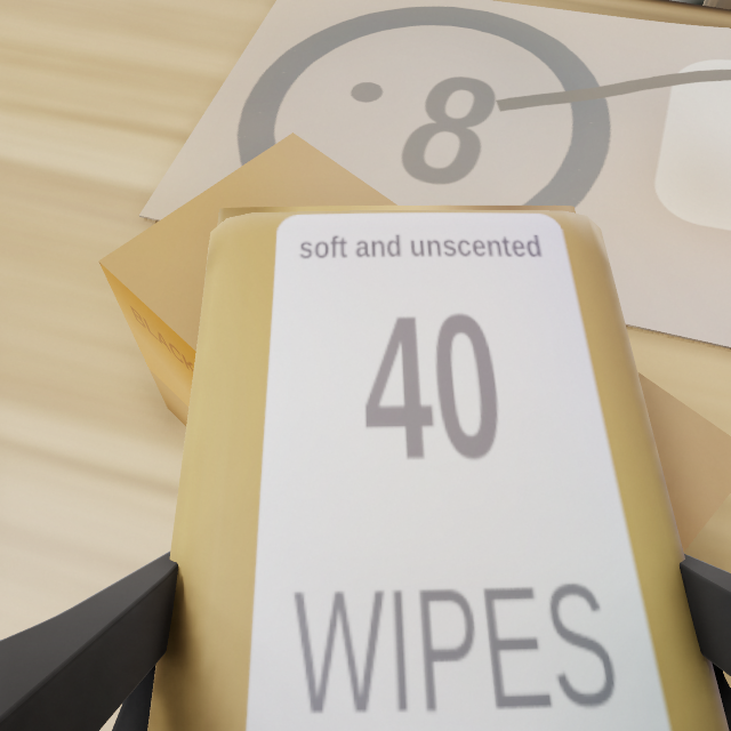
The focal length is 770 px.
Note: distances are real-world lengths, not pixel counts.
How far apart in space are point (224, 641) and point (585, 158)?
285 mm

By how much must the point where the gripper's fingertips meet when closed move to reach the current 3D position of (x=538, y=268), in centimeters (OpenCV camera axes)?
(2.0, -4.8, 0.9)

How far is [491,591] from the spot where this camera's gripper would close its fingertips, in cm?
2.1

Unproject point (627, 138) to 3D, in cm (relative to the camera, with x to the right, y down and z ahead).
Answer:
(11.3, -9.8, 33.1)

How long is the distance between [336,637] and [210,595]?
0.017m

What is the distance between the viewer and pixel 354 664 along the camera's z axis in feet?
0.300

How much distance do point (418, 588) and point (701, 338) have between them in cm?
21.5

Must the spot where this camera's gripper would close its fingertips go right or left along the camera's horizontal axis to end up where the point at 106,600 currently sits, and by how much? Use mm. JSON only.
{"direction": "left", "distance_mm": 37}

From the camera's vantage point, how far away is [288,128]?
33.8 centimetres

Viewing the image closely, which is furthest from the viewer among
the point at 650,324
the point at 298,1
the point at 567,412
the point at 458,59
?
the point at 298,1

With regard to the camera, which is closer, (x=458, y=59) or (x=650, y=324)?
(x=650, y=324)

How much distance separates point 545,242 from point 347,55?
27.3 centimetres

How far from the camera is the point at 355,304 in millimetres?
120

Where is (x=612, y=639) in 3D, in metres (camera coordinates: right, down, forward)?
(0.030, 0.033, 0.093)

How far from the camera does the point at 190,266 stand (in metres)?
0.197

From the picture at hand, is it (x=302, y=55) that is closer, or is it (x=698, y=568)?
(x=698, y=568)

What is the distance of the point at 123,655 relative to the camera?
8.1 centimetres

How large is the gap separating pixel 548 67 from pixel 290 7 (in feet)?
0.439

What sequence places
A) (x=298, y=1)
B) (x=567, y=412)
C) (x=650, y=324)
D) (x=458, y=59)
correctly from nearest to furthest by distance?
(x=567, y=412), (x=650, y=324), (x=458, y=59), (x=298, y=1)

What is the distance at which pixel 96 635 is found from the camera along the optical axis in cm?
7.4

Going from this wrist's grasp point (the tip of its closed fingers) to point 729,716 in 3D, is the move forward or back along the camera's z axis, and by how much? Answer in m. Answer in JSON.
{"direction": "back", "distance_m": 0.018}

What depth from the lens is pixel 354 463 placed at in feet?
0.347

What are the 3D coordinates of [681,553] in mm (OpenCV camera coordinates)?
(43, 25, 103)

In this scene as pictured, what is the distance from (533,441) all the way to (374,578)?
3.0 cm

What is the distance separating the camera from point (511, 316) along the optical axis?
0.119 m

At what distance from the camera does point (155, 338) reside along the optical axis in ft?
0.679

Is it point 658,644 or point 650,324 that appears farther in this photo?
point 650,324
